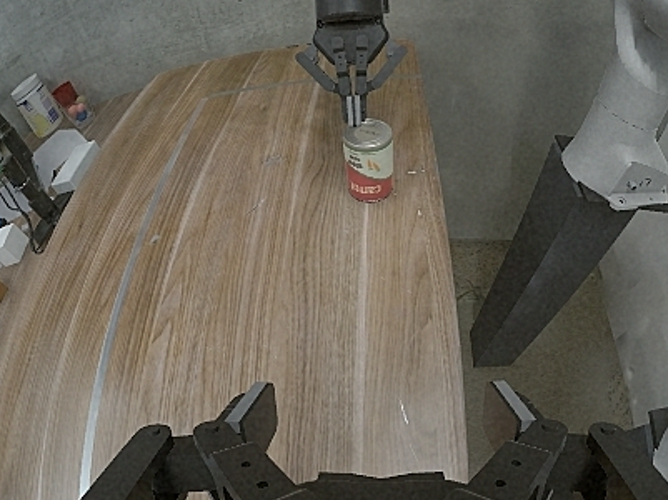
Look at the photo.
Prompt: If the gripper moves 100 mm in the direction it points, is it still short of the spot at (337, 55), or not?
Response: Yes

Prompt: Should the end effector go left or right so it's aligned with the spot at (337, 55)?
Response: Left

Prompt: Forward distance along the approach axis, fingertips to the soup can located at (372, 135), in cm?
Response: Approx. 33.1 cm

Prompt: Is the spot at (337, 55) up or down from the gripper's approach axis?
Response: Up

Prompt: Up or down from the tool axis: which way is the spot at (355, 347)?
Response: Down

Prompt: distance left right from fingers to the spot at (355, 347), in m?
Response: 0.026 m to the left

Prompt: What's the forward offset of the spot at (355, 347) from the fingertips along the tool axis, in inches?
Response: Approx. 10.3 in

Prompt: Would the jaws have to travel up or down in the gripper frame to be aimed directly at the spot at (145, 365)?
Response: Down

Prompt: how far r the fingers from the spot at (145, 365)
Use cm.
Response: Approx. 39.6 cm

